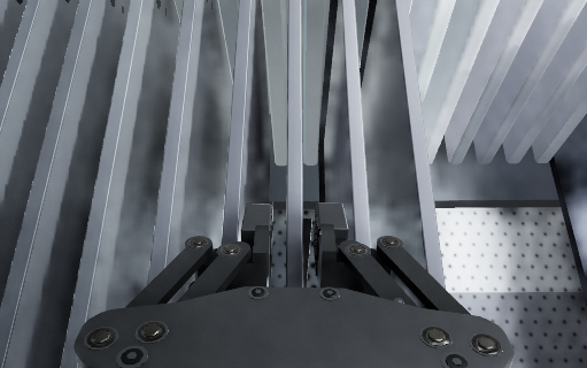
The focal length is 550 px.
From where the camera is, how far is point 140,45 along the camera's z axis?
0.231 m

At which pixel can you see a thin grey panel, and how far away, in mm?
(296,177), 193 mm

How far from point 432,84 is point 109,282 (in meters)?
0.273

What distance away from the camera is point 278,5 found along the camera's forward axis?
0.284m

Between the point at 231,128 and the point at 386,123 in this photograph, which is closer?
the point at 231,128

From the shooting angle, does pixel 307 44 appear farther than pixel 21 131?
Yes

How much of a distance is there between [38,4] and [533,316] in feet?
1.180

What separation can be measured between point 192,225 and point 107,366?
12.1 cm

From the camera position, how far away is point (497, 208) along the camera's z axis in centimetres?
42.5

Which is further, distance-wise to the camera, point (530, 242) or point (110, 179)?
point (530, 242)

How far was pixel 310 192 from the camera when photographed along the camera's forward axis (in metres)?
0.418

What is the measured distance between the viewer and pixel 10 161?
21.2 cm

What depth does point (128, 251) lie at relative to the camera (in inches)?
8.40

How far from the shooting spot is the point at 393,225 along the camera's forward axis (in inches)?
10.15

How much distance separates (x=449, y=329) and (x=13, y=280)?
13.7cm

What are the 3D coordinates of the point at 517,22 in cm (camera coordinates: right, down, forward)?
(12.1, -8.7, 29.5)

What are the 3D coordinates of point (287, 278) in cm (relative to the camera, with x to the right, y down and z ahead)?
(-0.2, 3.0, 17.6)

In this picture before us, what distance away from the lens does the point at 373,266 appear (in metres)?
0.142
